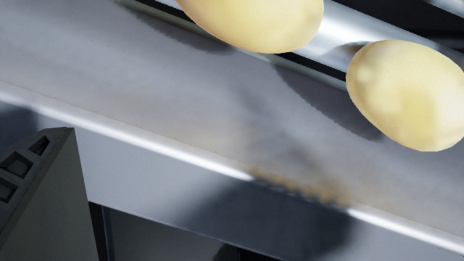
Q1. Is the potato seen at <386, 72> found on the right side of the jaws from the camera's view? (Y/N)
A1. Y

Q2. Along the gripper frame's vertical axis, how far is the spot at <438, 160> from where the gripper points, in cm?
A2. 4.6 centimeters down

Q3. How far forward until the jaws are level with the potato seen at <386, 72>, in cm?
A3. 5.5 centimeters

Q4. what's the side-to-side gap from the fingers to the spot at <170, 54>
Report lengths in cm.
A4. 3.0 centimeters to the left

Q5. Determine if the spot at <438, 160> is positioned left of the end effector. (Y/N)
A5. N

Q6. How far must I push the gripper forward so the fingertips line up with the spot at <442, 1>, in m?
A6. 0.086 meters

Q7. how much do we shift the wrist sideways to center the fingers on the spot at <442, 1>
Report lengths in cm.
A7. 5.9 centimeters to the right

